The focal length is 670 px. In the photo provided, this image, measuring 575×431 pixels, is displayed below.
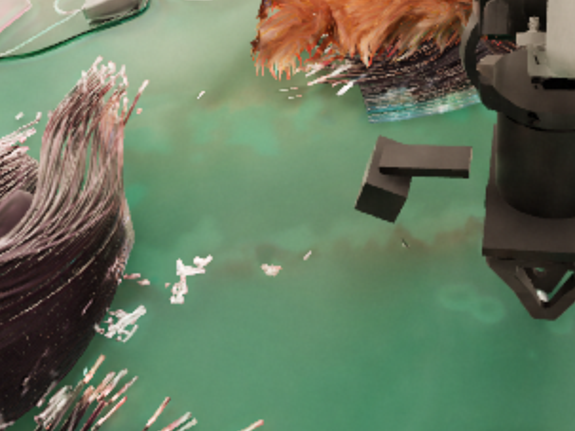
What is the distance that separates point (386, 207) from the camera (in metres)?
0.366

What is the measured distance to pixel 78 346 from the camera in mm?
488

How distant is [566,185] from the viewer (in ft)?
1.024

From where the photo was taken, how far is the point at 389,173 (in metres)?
0.363

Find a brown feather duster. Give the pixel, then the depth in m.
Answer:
[367,21], 0.642 m

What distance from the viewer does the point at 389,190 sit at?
35.7 cm

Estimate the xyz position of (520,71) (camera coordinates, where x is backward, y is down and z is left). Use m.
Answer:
(-0.313, -0.069, -0.112)

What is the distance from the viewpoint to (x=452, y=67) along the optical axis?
0.637 m

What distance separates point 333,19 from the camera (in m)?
0.629

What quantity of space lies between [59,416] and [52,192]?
5.99 inches

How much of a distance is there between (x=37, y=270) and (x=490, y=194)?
263 mm

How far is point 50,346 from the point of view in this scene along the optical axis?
45.8 centimetres

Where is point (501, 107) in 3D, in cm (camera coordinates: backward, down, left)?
(-30.4, -5.0, -10.0)

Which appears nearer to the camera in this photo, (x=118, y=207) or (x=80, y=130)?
(x=118, y=207)

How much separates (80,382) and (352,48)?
371 mm

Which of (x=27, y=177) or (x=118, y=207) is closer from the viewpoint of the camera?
(x=118, y=207)

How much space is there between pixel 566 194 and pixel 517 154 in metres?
0.031
